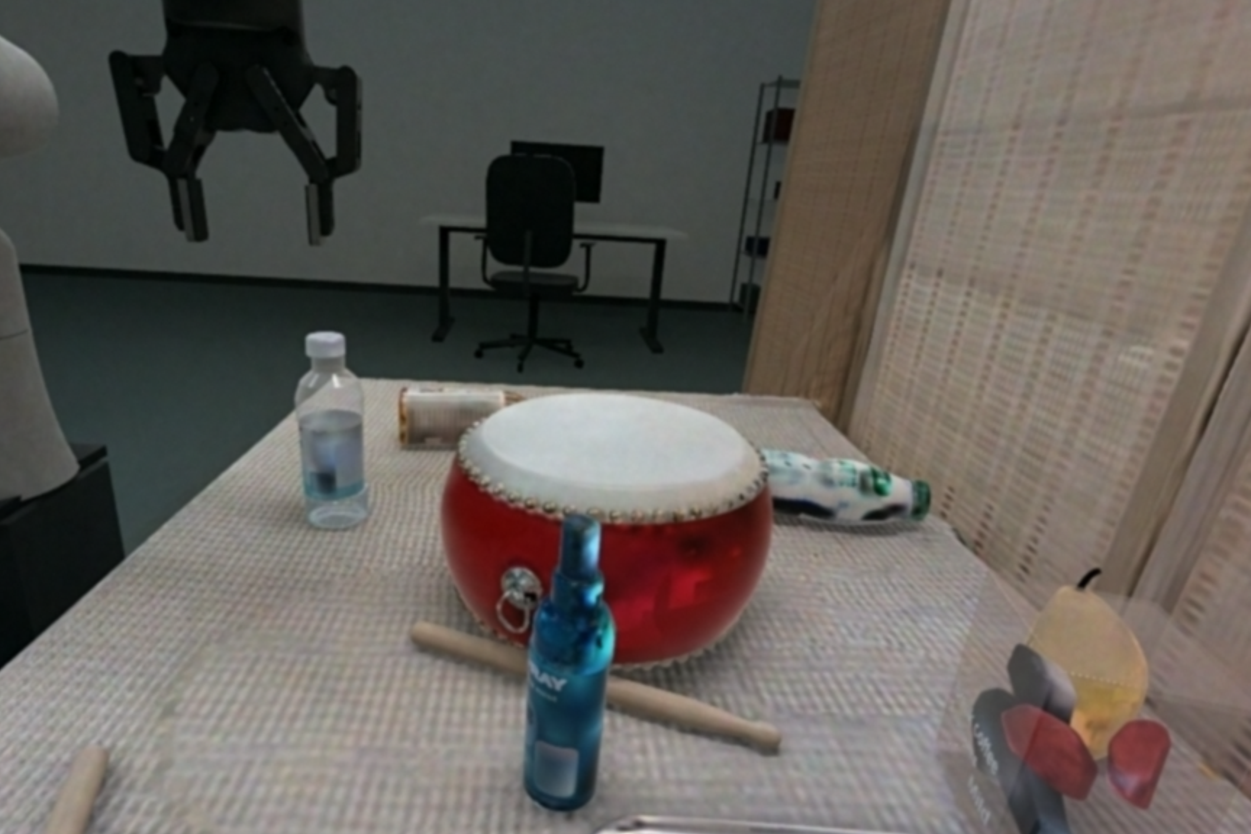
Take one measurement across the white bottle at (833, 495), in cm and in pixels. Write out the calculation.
True size ≈ 6.0 cm
Endpoints: (830, 521), (838, 458)
Apparent size = √((838 - 830)² + (521 - 458)²) = 64 px
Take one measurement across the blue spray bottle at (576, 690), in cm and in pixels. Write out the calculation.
True size ≈ 3.8 cm
Endpoints: (527, 685), (605, 693)
Apparent size = √((605 - 527)² + (693 - 685)²) = 78 px
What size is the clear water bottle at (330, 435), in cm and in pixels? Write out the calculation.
True size ≈ 14.7 cm
Endpoints: (327, 358), (335, 527)
Apparent size = √((335 - 327)² + (527 - 358)²) = 169 px
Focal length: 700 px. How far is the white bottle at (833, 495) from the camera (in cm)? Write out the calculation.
Distance from the camera = focal length · true size / apparent size = 700 · 6.0 / 64 = 65.6 cm
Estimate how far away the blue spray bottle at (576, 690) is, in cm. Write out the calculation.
Distance from the camera = focal length · true size / apparent size = 700 · 3.8 / 78 = 34.1 cm
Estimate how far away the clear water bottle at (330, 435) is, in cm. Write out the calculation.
Distance from the camera = focal length · true size / apparent size = 700 · 14.7 / 169 = 60.9 cm
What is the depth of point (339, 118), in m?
0.419
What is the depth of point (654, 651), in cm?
43.2
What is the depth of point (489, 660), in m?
0.443
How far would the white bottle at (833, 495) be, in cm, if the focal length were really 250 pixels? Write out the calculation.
Distance from the camera = focal length · true size / apparent size = 250 · 6.0 / 64 = 23.4 cm
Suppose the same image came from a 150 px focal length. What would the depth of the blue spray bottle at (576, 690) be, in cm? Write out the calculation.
Distance from the camera = focal length · true size / apparent size = 150 · 3.8 / 78 = 7.3 cm
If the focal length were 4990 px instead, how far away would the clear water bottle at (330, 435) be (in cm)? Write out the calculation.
Distance from the camera = focal length · true size / apparent size = 4990 · 14.7 / 169 = 434.0 cm
